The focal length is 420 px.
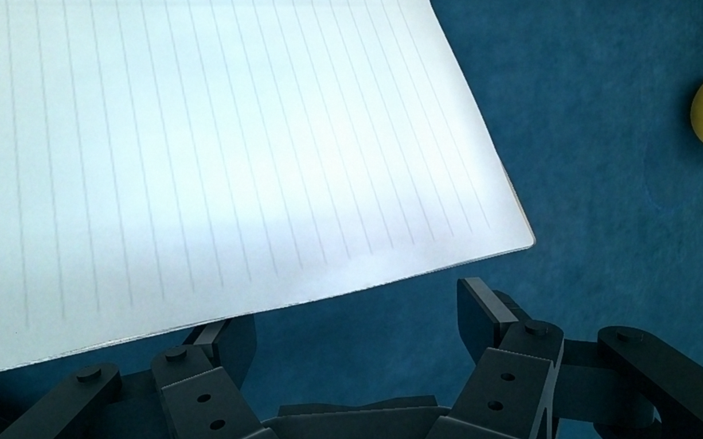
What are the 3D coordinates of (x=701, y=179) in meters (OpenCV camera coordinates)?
(0.259, -0.030, 0.317)

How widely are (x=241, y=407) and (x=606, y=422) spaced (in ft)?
0.267

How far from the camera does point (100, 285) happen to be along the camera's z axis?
11.2 cm

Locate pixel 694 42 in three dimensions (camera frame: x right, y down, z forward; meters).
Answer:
(0.235, -0.121, 0.294)

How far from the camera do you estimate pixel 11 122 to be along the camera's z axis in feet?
0.398

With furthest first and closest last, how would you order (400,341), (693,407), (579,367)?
(400,341)
(579,367)
(693,407)

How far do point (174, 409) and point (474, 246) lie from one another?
110 millimetres

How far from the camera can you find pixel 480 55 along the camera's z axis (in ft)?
0.753

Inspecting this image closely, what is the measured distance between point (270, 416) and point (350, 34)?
0.183 metres

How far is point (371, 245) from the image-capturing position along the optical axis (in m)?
0.140

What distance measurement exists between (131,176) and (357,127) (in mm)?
78

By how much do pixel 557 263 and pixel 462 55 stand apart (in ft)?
0.473

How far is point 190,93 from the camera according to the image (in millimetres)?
141

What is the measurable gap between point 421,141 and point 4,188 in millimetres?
133

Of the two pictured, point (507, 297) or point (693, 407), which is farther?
point (507, 297)

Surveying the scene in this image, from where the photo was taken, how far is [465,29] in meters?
0.224

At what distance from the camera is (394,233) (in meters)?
0.144

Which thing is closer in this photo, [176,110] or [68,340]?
[68,340]

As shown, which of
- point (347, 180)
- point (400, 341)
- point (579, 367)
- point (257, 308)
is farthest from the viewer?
point (400, 341)

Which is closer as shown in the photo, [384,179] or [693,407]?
[693,407]

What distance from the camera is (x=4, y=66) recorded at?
12.7 centimetres

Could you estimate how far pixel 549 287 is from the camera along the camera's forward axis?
0.891ft

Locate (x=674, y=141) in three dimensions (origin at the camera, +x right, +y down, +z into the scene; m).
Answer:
(0.226, -0.054, 0.300)
